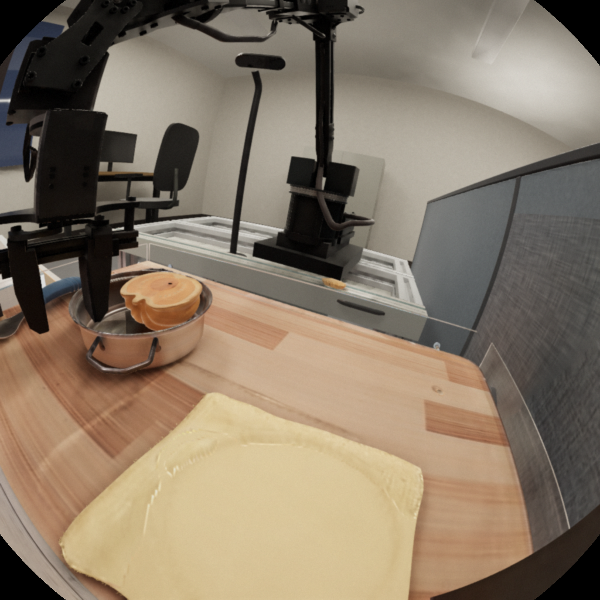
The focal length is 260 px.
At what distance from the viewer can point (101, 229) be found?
0.106 meters

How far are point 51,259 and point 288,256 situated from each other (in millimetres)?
332

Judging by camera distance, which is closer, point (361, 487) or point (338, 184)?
point (361, 487)

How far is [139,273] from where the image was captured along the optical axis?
0.185m

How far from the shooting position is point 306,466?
92 mm

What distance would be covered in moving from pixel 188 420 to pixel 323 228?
0.337 meters

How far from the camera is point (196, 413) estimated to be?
103 mm

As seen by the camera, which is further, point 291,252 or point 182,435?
point 291,252

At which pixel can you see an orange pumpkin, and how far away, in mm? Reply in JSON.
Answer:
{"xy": [152, 299], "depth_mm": 146}

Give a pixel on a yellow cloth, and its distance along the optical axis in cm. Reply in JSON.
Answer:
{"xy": [235, 530], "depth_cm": 6.1}

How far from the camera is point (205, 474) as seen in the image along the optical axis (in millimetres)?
79

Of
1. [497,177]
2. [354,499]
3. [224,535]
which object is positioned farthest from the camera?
[497,177]

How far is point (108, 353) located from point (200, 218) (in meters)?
0.745

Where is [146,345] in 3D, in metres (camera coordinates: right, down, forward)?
(-0.081, 0.024, 0.121)

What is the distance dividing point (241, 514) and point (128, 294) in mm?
145

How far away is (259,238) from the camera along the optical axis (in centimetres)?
57.7

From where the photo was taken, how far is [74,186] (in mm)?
69

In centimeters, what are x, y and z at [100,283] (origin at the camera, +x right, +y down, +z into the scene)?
(-10.8, -0.9, 11.4)

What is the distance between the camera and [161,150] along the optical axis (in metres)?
1.481
